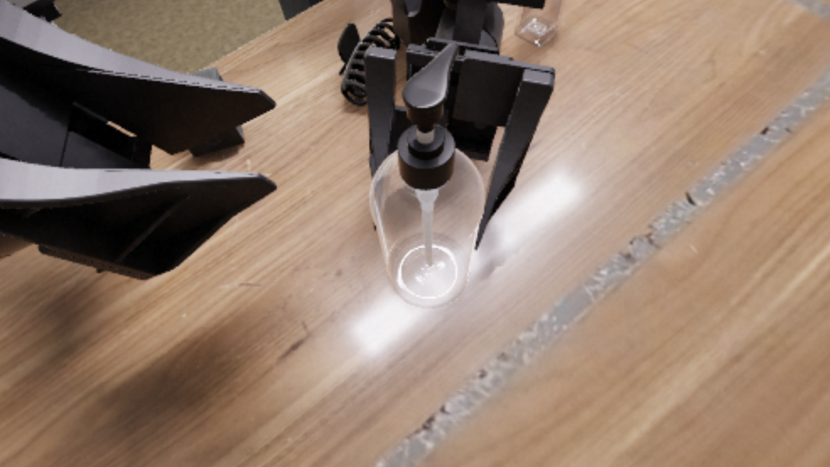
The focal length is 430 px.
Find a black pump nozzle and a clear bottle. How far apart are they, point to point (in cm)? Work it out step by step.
Black pump nozzle: pixel (419, 162), depth ≈ 21.3 cm
Clear bottle: pixel (409, 231), depth ≈ 24.0 cm
Offset across the image ≈ 3.3 cm
Depth offset = 24.0 - 21.3 = 2.7 cm
Total distance = √(offset across the image² + depth offset²) = √(3.3² + 2.7²) = 4.3 cm
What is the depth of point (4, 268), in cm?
40.8
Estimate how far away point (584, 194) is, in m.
0.39
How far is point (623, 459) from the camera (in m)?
0.30
